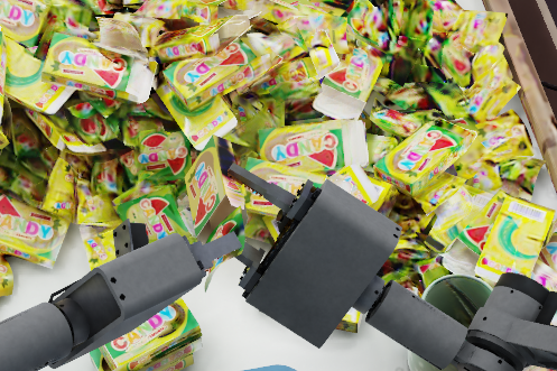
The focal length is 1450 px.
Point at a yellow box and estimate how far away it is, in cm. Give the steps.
Pixel: (532, 228)
Edges: (491, 232), (539, 251)
Span in pixels = sqrt((539 - 491)^2 + (251 - 232)^2) = 52 px
Actual span ≈ 5.4 cm
Depth = focal length * actual span / span in pixels = 1450 * 5.4 / 52 = 150.6 cm
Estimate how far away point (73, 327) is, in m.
1.132
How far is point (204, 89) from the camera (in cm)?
156.6
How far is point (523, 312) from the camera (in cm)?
134.3
